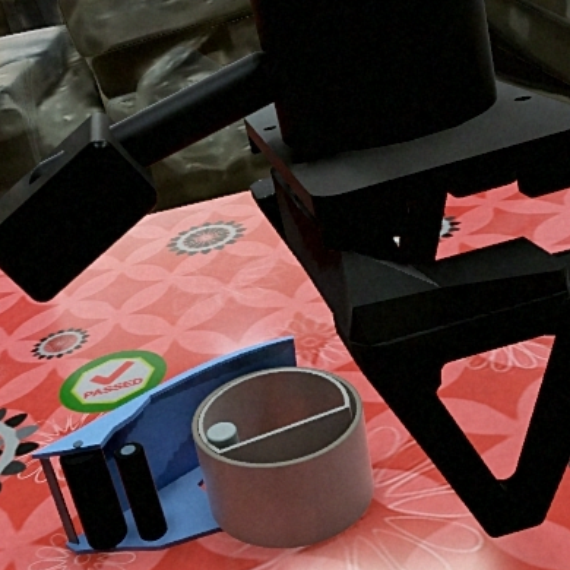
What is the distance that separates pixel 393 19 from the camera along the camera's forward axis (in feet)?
0.636

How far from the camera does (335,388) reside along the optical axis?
434 mm

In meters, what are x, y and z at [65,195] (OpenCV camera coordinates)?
(-0.052, -0.021, 0.200)

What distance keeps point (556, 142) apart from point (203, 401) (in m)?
0.284

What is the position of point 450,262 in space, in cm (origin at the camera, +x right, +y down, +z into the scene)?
(3.6, -0.5, 19.4)

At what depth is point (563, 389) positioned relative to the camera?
0.678ft

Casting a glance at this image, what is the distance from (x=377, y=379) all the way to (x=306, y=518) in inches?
9.11

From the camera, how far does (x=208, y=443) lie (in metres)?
0.406

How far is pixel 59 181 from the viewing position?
19.9 centimetres

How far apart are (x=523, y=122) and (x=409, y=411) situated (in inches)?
2.76

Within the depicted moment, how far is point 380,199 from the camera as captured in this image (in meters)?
0.185

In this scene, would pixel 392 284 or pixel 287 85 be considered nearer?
pixel 392 284

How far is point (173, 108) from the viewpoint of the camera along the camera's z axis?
214 mm

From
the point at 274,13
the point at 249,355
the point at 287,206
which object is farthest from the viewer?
the point at 249,355

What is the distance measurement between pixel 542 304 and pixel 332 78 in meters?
0.069

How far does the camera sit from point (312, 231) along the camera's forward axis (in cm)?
20.9

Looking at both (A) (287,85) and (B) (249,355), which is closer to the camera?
(A) (287,85)
